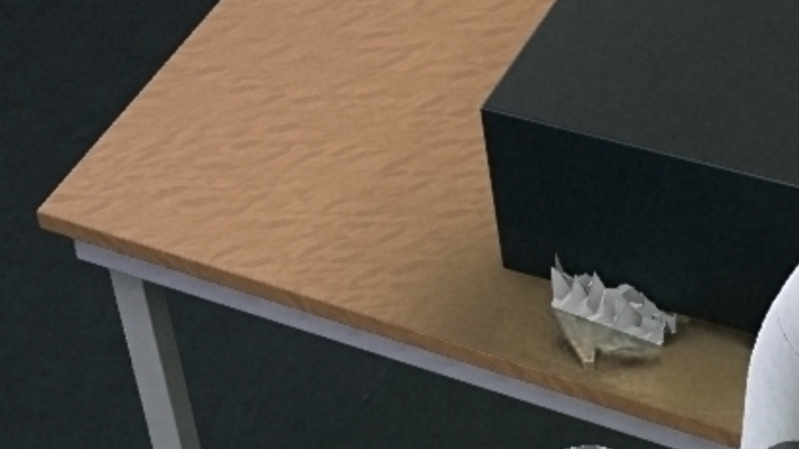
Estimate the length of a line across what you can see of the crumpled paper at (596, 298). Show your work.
Real size ≈ 12.7 cm
Endpoints: (551, 280), (674, 329)
Apparent size = √((674 − 551)² + (329 − 280)²) = 132 px
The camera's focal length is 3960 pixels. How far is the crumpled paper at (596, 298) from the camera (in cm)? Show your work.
Distance from the camera = focal length × real size ÷ apparent size = 3960 × 12.7 ÷ 132 = 381.0 cm
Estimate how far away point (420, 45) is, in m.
3.919
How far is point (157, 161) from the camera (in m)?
3.827
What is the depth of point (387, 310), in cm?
366.9
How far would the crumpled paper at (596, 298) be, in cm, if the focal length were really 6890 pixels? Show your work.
Distance from the camera = focal length × real size ÷ apparent size = 6890 × 12.7 ÷ 132 = 662.9 cm
